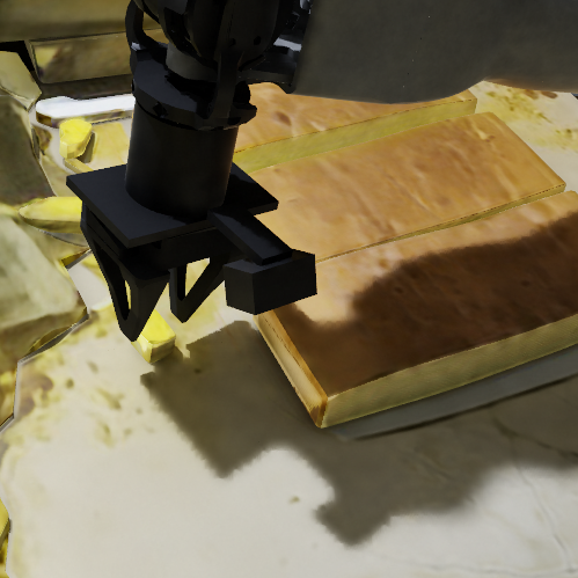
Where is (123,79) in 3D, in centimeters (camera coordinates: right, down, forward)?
(-14.3, -18.0, 86.3)

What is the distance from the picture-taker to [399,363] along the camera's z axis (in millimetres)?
615

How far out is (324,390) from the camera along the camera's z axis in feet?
1.973

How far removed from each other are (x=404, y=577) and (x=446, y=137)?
1.188 feet

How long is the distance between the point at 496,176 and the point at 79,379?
13.56 inches

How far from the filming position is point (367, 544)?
1.847ft

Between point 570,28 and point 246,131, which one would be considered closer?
point 570,28

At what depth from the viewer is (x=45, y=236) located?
2.251ft

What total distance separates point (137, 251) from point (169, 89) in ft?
0.306

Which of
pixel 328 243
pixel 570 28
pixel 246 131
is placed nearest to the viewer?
pixel 570 28

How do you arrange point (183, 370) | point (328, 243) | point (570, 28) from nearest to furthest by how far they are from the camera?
point (570, 28), point (183, 370), point (328, 243)

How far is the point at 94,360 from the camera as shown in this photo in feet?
2.087

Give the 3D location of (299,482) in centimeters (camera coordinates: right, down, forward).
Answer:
(0.6, 11.5, 58.8)

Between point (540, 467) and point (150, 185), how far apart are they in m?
0.295

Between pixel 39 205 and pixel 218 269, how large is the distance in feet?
0.569

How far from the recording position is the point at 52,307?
2.107 ft

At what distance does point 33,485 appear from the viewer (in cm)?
56.5

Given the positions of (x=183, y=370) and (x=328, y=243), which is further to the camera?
(x=328, y=243)

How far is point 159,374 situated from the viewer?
0.634m

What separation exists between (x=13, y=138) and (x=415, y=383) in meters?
0.357

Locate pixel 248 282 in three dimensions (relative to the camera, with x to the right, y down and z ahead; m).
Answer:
(-0.020, -0.003, 0.498)

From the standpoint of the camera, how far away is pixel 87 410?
0.607m

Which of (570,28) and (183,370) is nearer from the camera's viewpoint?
(570,28)
